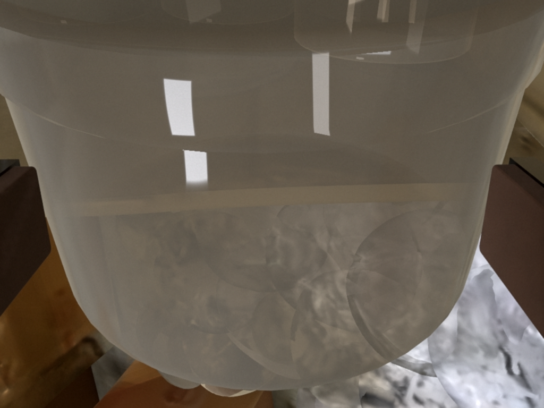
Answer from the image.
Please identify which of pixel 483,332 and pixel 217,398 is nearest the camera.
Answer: pixel 483,332
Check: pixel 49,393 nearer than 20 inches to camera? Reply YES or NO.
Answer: NO
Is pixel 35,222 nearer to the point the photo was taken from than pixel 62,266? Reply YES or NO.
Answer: YES
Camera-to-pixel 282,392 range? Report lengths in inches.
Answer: 29.9 inches
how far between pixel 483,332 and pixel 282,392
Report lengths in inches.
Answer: 17.5 inches
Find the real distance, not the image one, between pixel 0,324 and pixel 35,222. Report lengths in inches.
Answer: 27.4 inches
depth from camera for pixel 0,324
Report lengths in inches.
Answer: 27.1 inches
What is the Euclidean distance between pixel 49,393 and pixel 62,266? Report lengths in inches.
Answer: 8.0 inches
